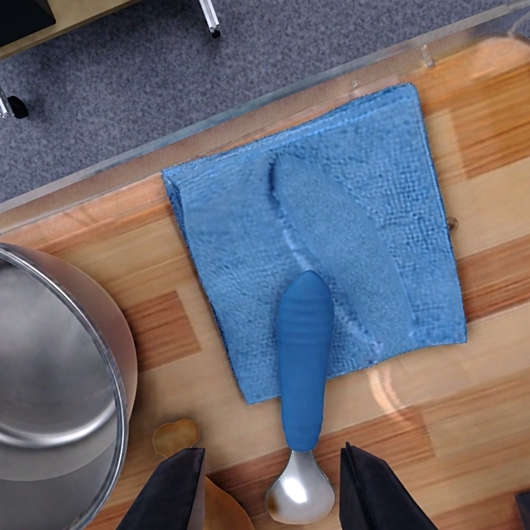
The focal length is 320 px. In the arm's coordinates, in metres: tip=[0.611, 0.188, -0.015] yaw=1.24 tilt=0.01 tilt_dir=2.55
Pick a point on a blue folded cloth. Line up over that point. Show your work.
Blue folded cloth: pixel (228, 207)
Going straight down, the gripper lands at: (270, 387)
Error right in the picture ≈ -0.017 m
Error up in the picture ≈ 0.078 m
Picture right, in the arm's axes = (cos(yaw), sin(yaw)) = (cos(1.24), sin(1.24)) = (0.325, 0.946)
Picture up, in the arm's axes = (-sin(yaw), cos(yaw)) = (-0.946, 0.325)
Move = error right * picture right + error up * picture up = -0.017 * (0.325, 0.946) + 0.078 * (-0.946, 0.325) = (-0.079, 0.009) m
Target = tip + move = (0.611, 0.188) + (-0.079, 0.009) = (0.532, 0.197) m
Distance to move = sqrt((-0.079)^2 + 0.009^2) = 0.080 m
Lined up before moving (within 0.02 m)? 0.080 >= 0.02, so no
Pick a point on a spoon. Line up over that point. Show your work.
Spoon: pixel (308, 337)
Going straight down, the gripper lands at: (270, 387)
Error right in the picture ≈ 0.015 m
Error up in the picture ≈ 0.028 m
Picture right, in the arm's axes = (cos(yaw), sin(yaw)) = (cos(1.24), sin(1.24)) = (0.325, 0.946)
Picture up, in the arm's axes = (-sin(yaw), cos(yaw)) = (-0.946, 0.325)
Move = error right * picture right + error up * picture up = 0.015 * (0.325, 0.946) + 0.028 * (-0.946, 0.325) = (-0.022, 0.023) m
Target = tip + move = (0.611, 0.188) + (-0.022, 0.023) = (0.589, 0.211) m
Distance to move = sqrt((-0.022)^2 + 0.023^2) = 0.032 m
Lined up before moving (within 0.02 m)? 0.032 >= 0.02, so no
